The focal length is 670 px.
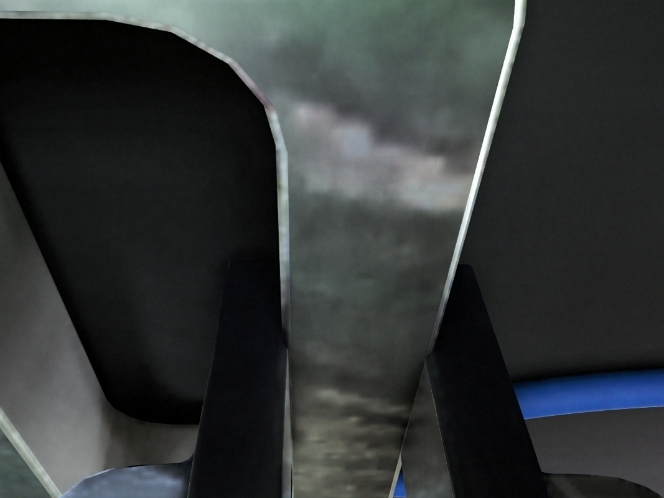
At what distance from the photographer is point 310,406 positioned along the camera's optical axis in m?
0.068

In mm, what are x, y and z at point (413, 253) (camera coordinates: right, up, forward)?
(6, 0, 51)

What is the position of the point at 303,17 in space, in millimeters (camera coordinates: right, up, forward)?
(-2, 12, 36)

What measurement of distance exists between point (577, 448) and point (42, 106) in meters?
0.121

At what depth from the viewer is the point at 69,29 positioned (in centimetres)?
6.3

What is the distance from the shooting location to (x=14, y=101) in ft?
0.228

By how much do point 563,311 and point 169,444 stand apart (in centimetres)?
6.8

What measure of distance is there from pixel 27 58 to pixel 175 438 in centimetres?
7.0

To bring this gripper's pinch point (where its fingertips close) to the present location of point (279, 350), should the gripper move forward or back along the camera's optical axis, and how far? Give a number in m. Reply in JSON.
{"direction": "back", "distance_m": 0.020}

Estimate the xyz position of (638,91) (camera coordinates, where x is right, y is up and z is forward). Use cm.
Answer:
(3.2, 1.7, 7.2)

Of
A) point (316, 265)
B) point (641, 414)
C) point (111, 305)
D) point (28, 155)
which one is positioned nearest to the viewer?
point (316, 265)

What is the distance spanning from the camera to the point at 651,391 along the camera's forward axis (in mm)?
110

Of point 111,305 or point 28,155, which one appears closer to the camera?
point 28,155

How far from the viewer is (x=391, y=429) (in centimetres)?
7.3

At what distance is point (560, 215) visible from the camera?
86 millimetres

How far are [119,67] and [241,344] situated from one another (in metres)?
0.031

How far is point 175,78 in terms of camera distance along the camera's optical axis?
2.68 inches

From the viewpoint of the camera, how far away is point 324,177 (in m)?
0.045

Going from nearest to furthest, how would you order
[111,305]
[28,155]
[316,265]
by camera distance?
[316,265]
[28,155]
[111,305]

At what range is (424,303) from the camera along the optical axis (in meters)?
0.055

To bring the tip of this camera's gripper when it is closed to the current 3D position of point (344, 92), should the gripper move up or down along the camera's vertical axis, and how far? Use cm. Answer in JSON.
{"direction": "up", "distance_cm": 1.9}

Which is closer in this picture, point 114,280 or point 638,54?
point 638,54

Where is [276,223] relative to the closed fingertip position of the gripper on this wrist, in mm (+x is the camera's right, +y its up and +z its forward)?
(-9, 13, 6)

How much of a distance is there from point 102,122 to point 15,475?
0.146 feet

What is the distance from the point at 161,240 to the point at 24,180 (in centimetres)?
1.8

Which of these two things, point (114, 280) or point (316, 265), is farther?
point (114, 280)

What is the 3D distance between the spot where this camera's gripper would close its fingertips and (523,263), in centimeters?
2.9
